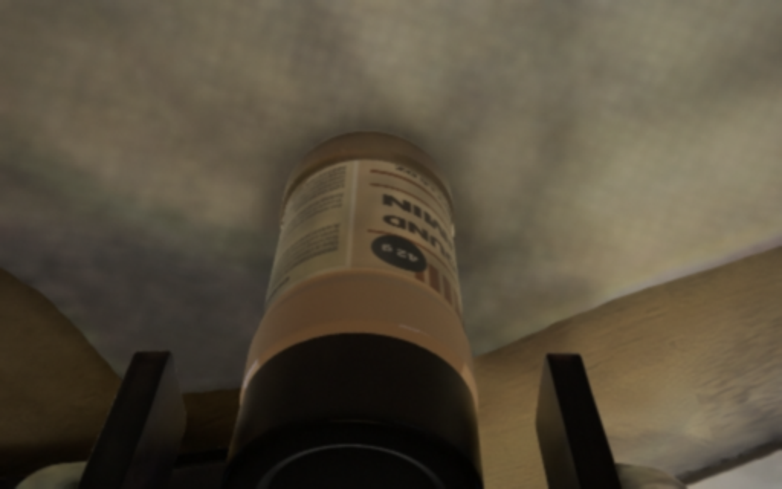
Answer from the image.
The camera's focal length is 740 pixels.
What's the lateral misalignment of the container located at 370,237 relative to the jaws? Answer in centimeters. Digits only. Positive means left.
-0.2
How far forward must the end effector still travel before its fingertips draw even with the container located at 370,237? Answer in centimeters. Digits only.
0.8
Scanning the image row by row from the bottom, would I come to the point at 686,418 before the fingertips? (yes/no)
Yes.
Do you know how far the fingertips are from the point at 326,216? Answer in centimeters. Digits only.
3.1
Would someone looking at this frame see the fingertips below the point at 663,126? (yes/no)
Yes.
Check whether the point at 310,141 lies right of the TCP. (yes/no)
No.
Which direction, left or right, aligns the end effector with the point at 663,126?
right
